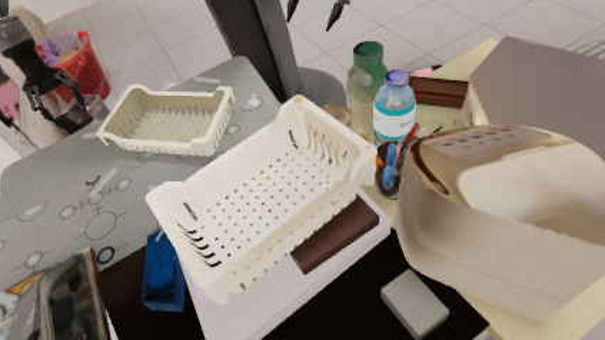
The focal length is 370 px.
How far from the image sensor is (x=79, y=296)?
2.185 feet

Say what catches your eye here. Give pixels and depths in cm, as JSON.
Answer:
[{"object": "dark brown rectangular block", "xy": [364, 216], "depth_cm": 61.0}, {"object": "white plastic slotted basket", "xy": [223, 95], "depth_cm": 89.8}]

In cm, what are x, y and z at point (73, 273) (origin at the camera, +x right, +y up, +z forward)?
(-44.5, -20.1, 69.5)

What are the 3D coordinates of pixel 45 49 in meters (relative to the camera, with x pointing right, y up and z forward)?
(-1.581, 0.740, 2.093)

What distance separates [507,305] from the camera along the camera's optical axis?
565mm

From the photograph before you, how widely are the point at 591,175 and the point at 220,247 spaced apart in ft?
1.582

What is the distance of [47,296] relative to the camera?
2.207ft

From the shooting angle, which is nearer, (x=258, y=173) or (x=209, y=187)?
(x=209, y=187)

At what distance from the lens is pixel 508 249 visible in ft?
1.512

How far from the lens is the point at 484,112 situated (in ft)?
1.965

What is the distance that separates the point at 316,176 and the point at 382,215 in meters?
0.129

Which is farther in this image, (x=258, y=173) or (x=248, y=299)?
(x=258, y=173)

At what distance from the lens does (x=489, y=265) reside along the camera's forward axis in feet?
1.654

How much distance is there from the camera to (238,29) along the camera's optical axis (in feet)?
3.898

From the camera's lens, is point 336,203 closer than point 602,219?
No

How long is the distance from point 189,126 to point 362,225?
0.555 meters

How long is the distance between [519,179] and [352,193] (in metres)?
0.208

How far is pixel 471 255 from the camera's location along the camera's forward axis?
0.506 m
